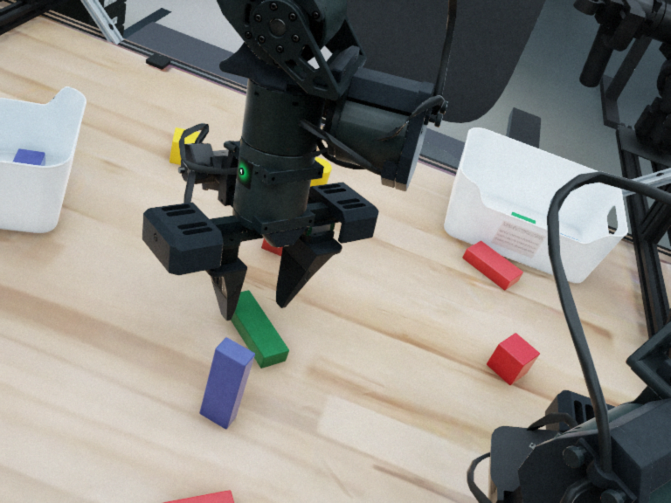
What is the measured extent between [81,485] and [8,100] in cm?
39.5

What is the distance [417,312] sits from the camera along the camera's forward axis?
69.8 centimetres

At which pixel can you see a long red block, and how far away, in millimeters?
(494, 273), 765 millimeters

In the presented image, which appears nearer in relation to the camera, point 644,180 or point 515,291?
point 515,291

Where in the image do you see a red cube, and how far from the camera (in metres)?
(521, 358), 0.642 metres

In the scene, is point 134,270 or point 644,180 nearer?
point 134,270

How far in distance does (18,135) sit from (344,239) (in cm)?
36.2

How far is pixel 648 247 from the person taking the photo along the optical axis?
0.880 m

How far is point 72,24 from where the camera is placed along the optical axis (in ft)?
3.131

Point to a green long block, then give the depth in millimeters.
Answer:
(271,350), 587 millimeters

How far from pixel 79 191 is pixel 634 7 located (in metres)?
0.732

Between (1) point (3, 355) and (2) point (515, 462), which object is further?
(1) point (3, 355)

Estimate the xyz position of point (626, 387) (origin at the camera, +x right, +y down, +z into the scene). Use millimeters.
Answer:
(288, 135, 698)

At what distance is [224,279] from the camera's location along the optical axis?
1.731 feet

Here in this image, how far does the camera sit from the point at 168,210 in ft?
1.721

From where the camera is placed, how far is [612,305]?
79.9 centimetres

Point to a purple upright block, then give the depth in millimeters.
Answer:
[232,385], 504 millimeters

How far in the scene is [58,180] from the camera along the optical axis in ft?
1.973

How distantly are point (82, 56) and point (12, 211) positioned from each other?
359 mm

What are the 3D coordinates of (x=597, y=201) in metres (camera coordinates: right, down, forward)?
(0.324, -0.062, 0.873)

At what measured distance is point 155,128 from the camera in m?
0.818
